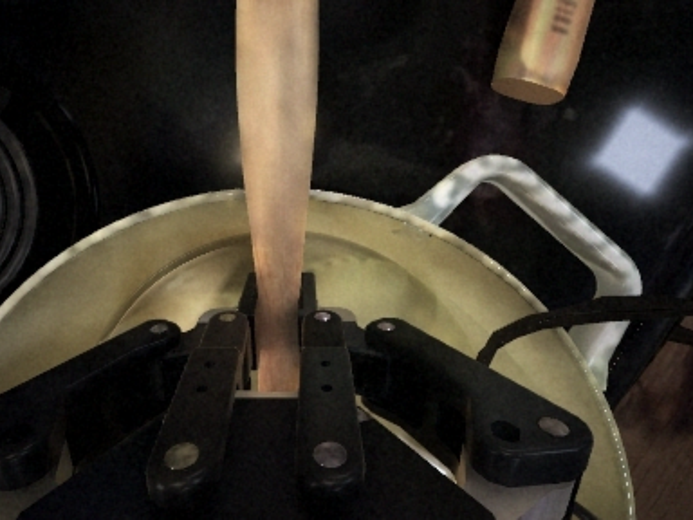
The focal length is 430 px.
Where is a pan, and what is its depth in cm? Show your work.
Location: (562, 31)
Opposite edges: (503, 35), (579, 56)
Size in pixels = sqrt((579 - 503)^2 + (56 - 35)^2) = 79 px
True size: about 3.5 cm
Distance = focal length * true size / size in pixels = 430 * 3.5 / 79 = 19.1 cm
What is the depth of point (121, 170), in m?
0.257
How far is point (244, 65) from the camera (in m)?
0.115
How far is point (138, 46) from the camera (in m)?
0.254
